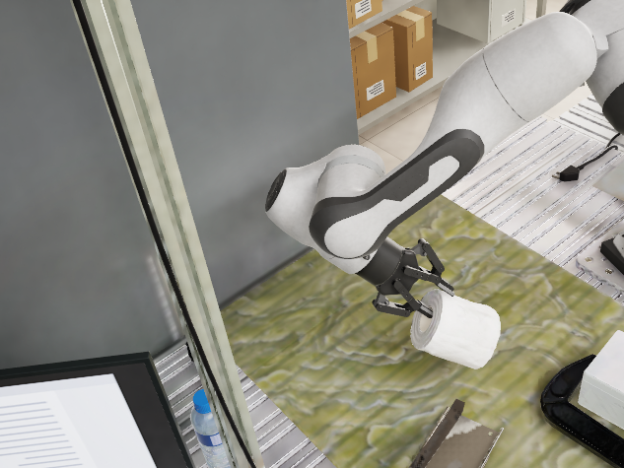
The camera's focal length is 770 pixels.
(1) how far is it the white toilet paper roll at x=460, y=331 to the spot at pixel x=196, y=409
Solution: 1.4 feet
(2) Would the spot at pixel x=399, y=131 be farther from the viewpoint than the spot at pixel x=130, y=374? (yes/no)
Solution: yes
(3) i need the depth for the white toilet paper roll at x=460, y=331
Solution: 4.0 feet
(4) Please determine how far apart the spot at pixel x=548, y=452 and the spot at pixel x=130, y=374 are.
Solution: 2.2 feet
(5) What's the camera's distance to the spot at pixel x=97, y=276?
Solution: 4.2 feet
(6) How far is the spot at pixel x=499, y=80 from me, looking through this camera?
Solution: 3.0 feet
